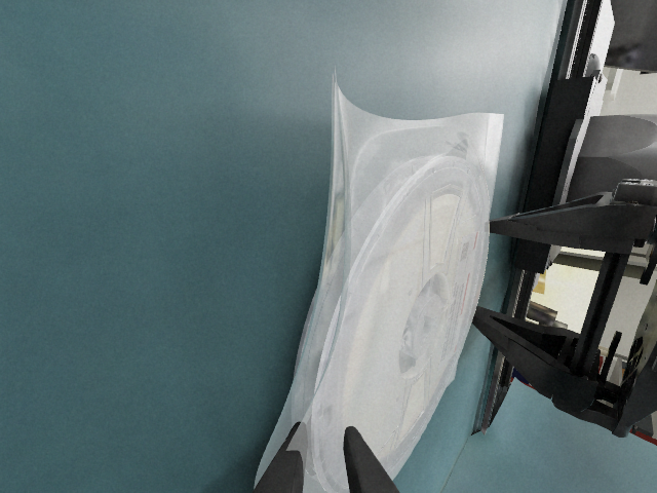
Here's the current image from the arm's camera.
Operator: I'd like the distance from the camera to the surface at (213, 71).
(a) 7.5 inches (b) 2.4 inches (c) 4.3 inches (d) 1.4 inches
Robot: b
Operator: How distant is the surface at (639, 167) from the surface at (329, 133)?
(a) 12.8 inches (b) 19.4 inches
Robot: a
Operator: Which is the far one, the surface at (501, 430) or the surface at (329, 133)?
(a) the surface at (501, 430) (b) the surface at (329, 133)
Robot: a
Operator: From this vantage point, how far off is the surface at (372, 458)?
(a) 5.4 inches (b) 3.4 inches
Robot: b
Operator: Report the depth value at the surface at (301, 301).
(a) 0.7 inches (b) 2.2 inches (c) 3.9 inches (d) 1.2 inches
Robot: c
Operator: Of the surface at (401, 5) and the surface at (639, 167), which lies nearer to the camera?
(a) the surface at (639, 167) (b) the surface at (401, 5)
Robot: b
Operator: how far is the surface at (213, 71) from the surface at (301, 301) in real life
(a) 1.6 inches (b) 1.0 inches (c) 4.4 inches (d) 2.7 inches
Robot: d
